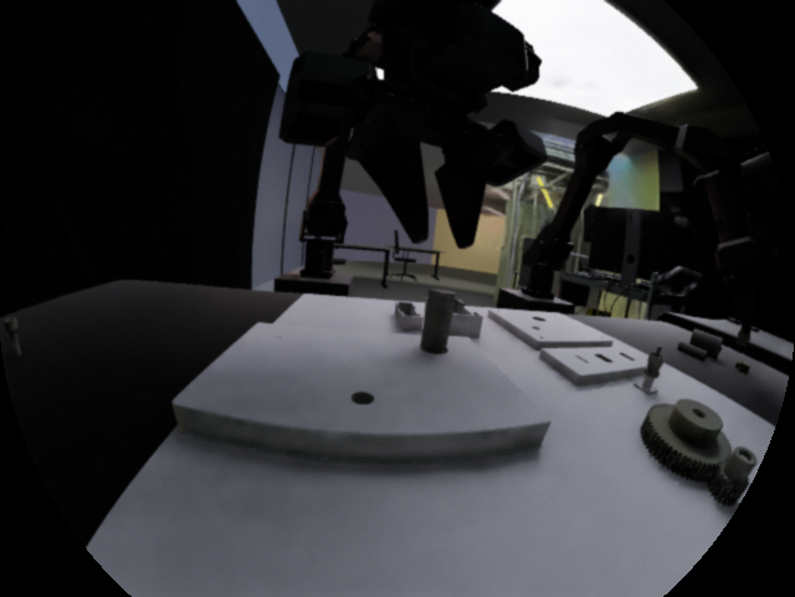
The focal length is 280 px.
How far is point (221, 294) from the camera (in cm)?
31.0
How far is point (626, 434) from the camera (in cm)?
9.5
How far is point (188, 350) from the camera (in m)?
0.153
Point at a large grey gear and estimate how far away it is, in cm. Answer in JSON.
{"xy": [662, 430], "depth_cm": 7.8}
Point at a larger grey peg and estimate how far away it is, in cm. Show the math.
Location: (434, 325)
Endpoints: (432, 353), (442, 290)
Size in pixels = √((442 - 432)² + (353 - 290)²) = 64 px
Real size ≈ 3.8 cm
Depth = focal length × real size / size in pixels = 280 × 3.8 / 64 = 16.6 cm
